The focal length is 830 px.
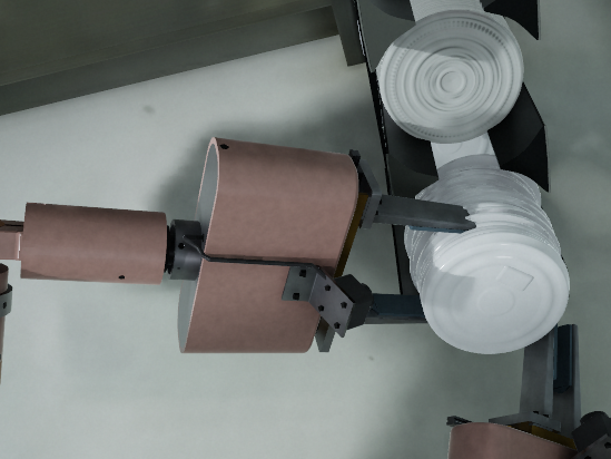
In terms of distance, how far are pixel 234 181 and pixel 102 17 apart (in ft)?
1.233

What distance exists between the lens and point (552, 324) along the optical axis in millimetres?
536

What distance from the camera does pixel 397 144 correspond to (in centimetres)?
55.8

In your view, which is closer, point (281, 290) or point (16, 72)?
point (281, 290)

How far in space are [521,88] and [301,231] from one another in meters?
0.206

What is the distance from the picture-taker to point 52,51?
0.749 metres

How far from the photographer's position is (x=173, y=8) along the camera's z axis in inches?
29.16

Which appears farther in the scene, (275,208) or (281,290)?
(281,290)

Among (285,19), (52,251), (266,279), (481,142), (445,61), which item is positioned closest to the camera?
(52,251)

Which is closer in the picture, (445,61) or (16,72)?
(445,61)

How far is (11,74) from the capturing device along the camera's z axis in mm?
755

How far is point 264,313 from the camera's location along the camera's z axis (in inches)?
20.02

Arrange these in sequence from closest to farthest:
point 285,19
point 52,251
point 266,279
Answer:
point 52,251
point 266,279
point 285,19

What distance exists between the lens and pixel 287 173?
0.460 metres

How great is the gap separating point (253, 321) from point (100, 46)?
0.354 metres

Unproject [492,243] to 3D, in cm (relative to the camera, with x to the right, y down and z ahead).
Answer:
(11.4, 0.8, 50.3)

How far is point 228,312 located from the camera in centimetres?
50.1

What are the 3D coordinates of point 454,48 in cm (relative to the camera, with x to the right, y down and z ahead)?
(9.9, -12.0, 54.5)

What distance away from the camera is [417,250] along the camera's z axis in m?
0.549

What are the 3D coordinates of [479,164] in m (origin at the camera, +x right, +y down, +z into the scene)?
(0.124, -0.046, 0.587)

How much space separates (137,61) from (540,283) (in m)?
0.490

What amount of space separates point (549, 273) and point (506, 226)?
0.039m

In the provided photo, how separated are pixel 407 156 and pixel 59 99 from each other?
1.534ft
